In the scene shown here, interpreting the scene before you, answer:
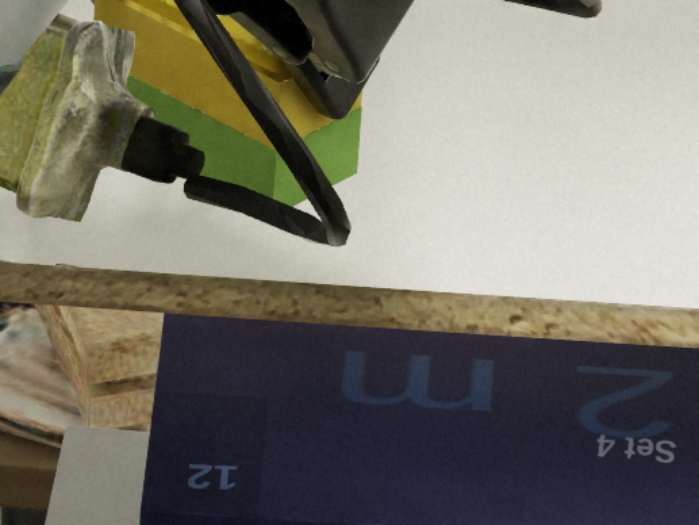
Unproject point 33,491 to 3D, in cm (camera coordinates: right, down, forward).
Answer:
(-12.5, 9.1, 176.2)

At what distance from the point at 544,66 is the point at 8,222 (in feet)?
0.579

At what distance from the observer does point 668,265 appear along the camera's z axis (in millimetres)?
1185

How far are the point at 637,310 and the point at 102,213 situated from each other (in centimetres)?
14.6

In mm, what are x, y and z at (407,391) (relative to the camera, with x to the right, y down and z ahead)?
(18, 39, 1349)

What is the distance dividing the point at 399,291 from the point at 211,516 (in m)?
0.147

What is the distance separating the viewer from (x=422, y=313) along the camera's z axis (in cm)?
117.2

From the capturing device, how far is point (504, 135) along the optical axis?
1239 mm

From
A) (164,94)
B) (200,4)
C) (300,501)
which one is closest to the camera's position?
(200,4)

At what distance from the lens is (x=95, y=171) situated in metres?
0.944

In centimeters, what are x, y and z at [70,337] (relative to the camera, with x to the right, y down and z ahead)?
(-11.0, 3.0, 176.8)

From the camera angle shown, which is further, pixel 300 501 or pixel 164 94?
pixel 300 501

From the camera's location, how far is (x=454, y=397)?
1348 millimetres

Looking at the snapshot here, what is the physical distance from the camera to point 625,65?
1277mm

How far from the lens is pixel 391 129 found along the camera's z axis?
4.066 ft

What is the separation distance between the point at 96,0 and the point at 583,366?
29.4 centimetres

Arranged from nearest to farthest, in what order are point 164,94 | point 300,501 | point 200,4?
point 200,4, point 164,94, point 300,501

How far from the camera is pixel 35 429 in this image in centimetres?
176.4

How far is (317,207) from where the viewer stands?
862mm

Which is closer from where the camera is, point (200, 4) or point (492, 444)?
point (200, 4)

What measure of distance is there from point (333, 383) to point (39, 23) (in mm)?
529

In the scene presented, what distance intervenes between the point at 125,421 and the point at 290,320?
1.963ft
